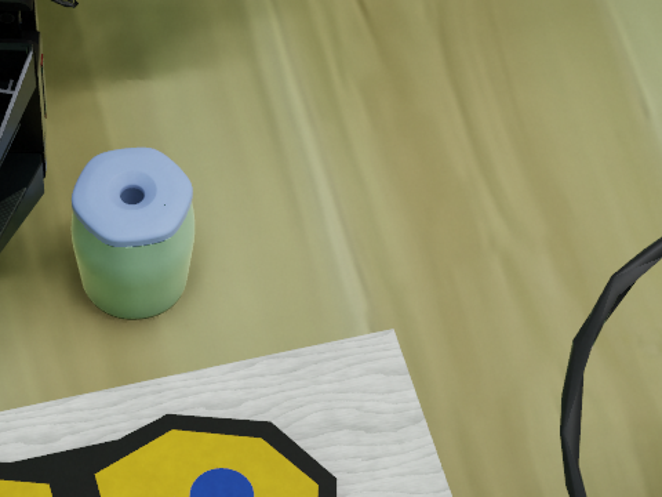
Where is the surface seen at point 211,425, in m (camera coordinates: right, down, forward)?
(-0.041, 0.061, 1.032)

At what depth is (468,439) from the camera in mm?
1155

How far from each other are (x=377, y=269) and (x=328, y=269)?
0.064ft

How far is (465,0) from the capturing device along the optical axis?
1.29 metres

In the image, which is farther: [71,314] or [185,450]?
[71,314]

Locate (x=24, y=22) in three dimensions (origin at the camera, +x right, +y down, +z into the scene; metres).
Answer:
(-0.113, -0.083, 1.095)

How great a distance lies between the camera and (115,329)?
1.18 m

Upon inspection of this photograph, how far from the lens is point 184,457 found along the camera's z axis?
102.4 centimetres

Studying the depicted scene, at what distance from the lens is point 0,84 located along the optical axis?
1084 mm

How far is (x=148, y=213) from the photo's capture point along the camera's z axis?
1.14m

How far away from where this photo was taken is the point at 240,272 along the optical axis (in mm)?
1198

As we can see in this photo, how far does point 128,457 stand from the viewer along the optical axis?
1.02 meters

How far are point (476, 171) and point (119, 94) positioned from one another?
15.4cm

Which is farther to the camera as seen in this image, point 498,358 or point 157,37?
point 157,37

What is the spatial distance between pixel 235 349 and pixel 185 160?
3.79 inches

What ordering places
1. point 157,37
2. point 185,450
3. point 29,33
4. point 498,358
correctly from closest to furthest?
point 185,450 → point 29,33 → point 498,358 → point 157,37

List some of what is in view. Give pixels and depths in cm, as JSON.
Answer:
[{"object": "green container", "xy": [108, 269], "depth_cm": 115.1}]

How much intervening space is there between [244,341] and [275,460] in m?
0.16
